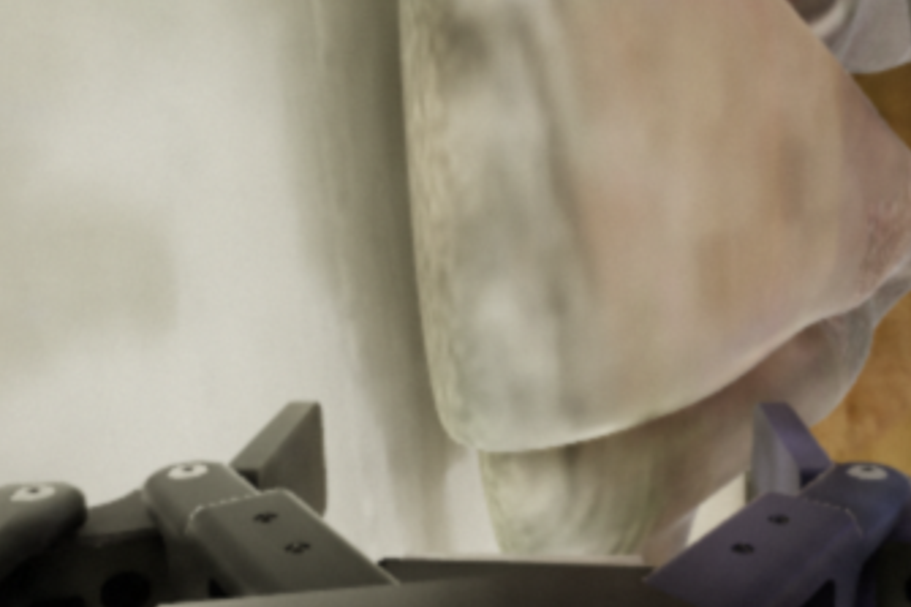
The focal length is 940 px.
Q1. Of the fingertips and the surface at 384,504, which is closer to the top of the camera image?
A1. The fingertips are nearer the top of the camera image than the surface at 384,504.

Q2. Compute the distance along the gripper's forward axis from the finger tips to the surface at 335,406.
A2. The surface at 335,406: 7.6 cm.

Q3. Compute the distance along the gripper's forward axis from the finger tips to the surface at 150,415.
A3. The surface at 150,415: 0.9 cm.

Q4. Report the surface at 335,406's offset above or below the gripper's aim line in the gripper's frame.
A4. It's 1.7 cm down in the gripper's frame.

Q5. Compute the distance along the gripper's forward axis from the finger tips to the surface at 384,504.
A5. The surface at 384,504: 9.7 cm.

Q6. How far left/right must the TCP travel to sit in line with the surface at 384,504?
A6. From here, 5.2 cm to the left.

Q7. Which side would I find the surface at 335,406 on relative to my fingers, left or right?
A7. I'm going with left.

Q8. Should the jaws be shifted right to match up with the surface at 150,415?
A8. no

